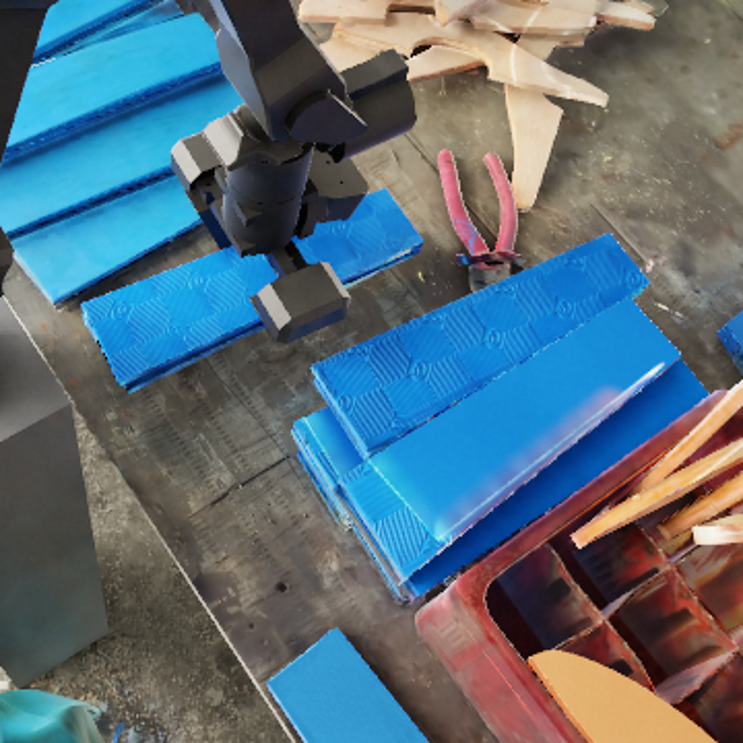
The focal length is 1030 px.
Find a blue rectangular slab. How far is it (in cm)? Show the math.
Pixel: (506, 413)
Edges: (476, 392), (540, 472)
Size in the image = sqrt((540 - 476)**2 + (472 - 392)**2) = 102 px
Actual size ~ 7.3 cm
Depth = focal length * actual size / size in the image = 1030 * 7.3 / 102 = 73.7 cm
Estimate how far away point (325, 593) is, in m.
0.800
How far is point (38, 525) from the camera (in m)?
0.879
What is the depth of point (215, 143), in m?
0.665
